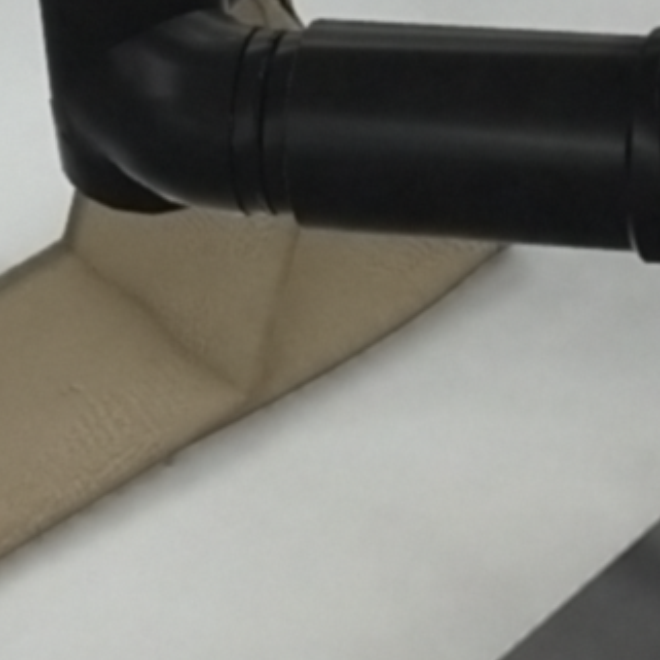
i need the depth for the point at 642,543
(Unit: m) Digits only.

3.42

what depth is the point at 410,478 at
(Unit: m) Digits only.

2.37

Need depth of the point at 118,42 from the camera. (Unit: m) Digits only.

1.81

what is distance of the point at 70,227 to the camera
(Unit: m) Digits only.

2.46

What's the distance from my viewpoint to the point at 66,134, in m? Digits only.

1.86

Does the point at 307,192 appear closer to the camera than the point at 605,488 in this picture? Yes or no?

yes

